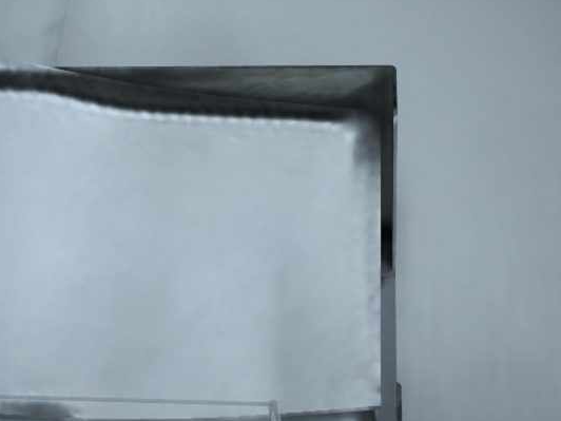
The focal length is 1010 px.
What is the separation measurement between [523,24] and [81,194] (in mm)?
262

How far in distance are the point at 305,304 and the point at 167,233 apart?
0.053 m

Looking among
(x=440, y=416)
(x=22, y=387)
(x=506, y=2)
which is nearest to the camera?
(x=22, y=387)

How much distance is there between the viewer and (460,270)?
0.430 m

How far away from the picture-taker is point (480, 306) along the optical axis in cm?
42.0

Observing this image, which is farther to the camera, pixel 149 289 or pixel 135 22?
pixel 135 22

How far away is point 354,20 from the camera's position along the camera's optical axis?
0.511m

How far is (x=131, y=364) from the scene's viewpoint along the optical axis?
30.8 cm

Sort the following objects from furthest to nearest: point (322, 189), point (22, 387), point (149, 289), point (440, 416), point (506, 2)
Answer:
1. point (506, 2)
2. point (440, 416)
3. point (322, 189)
4. point (149, 289)
5. point (22, 387)

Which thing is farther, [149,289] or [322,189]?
[322,189]

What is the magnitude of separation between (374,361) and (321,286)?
3.3cm

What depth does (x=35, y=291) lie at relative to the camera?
317 millimetres

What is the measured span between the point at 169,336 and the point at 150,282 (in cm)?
2.1

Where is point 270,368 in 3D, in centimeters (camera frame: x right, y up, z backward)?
(-0.3, -4.8, -30.9)

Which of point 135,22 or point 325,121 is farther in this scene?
point 135,22

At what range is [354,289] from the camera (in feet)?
1.068

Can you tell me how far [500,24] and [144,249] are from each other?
0.252 meters

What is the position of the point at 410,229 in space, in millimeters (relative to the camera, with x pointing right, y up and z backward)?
(56, -8, -442)

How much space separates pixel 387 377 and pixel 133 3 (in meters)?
0.245

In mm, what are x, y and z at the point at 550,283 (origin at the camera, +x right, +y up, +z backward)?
(112, -30, -424)

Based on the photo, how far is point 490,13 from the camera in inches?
20.00

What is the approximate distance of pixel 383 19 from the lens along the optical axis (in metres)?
0.510

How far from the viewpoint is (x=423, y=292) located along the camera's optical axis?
425mm
